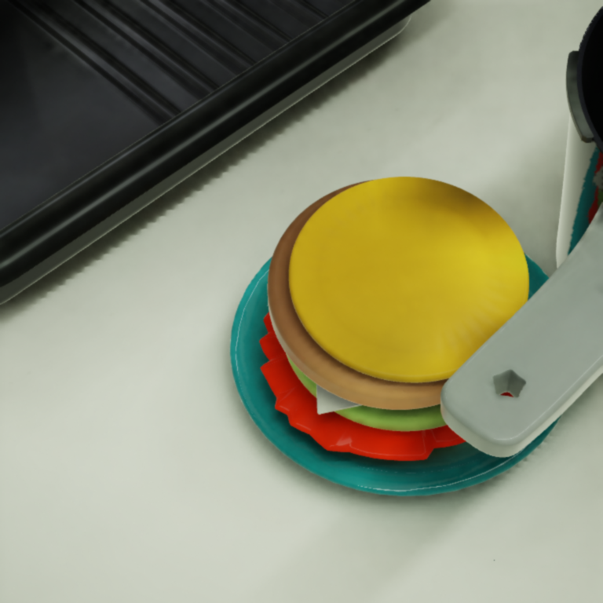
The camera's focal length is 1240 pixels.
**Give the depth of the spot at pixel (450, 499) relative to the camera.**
341 mm

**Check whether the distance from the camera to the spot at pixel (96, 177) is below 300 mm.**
no

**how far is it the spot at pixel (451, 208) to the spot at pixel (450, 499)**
80 mm

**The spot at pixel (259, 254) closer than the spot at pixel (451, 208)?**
no

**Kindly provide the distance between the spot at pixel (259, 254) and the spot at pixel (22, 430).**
93 mm

